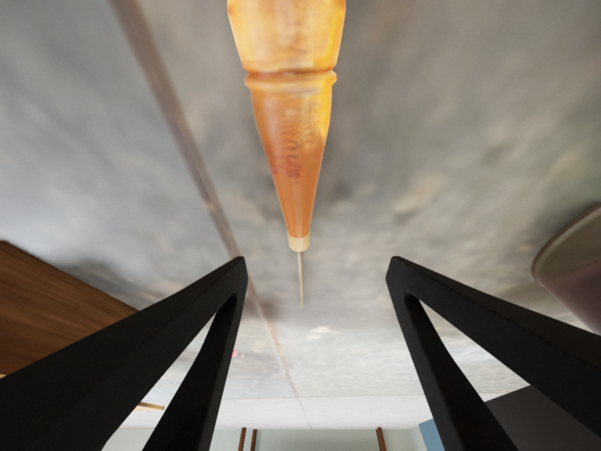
> Determine whether point <563, 265> is located at a distance greater than 0.084 meters from the camera.
Yes.
> Need depth of point <284, 9> from the camera. Answer in a sentence.
Point <284, 9> is at a depth of 0.047 meters.
> how far away is point <245, 63> from the camera in this shot
Answer in a sentence.
The distance from the camera to point <245, 63> is 0.062 meters.
> What's the length of the vector from point <260, 134> to point <29, 285>? Answer in a sentence.
Measured point to point, point <260, 134> and point <29, 285> are 0.254 meters apart.
> I need to know which is nearer the camera, point <240, 280> or point <81, 317>. Answer in a sentence.
From the camera's viewpoint, the closer of point <240, 280> and point <81, 317> is point <240, 280>.
> Point <29, 285> is how far from the camera? Answer in a sentence.
The depth of point <29, 285> is 0.161 meters.
> Taking 0.17 meters as the threshold, is point <260, 134> beyond it from the camera?
No.
